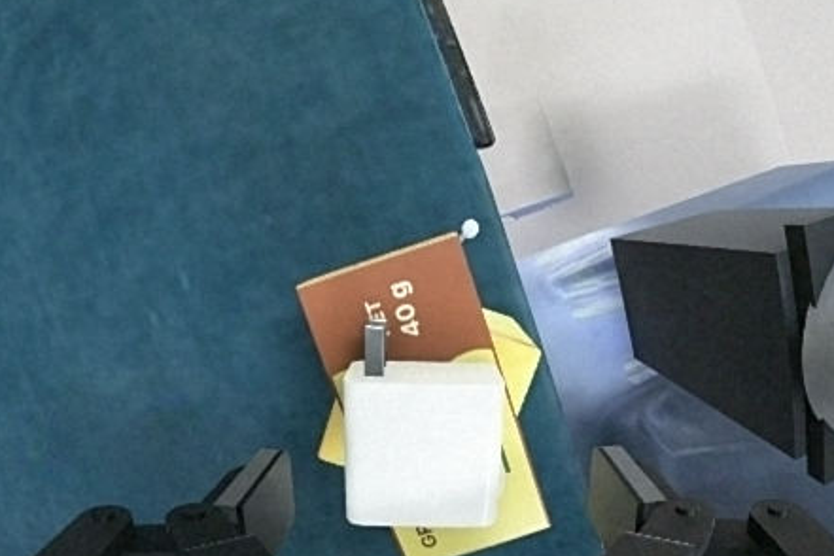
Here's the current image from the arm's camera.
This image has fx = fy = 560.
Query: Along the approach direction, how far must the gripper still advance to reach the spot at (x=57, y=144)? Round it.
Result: 13 centimeters
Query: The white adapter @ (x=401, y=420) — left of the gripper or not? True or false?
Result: True
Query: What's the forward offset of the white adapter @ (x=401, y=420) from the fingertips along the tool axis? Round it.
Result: 2 centimeters
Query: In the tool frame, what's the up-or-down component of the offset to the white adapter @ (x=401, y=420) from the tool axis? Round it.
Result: Up by 1 centimeter
